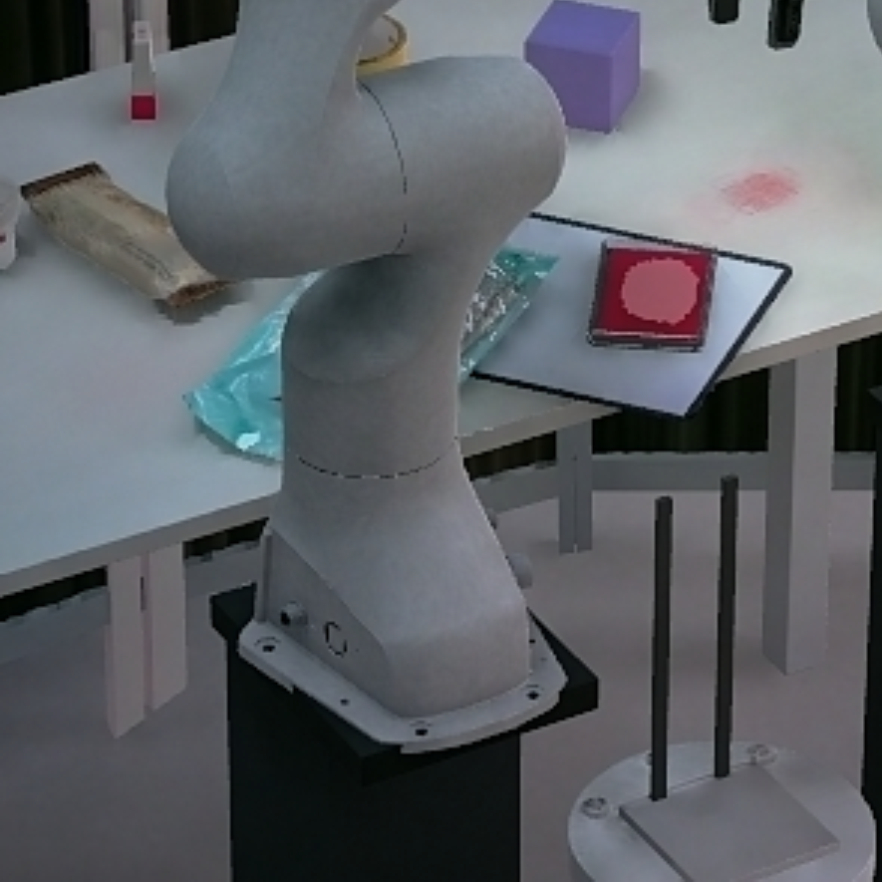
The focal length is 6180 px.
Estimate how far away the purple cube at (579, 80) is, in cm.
462.3
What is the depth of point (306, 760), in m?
3.94
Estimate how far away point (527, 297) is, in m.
4.29
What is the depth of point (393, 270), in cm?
381.3
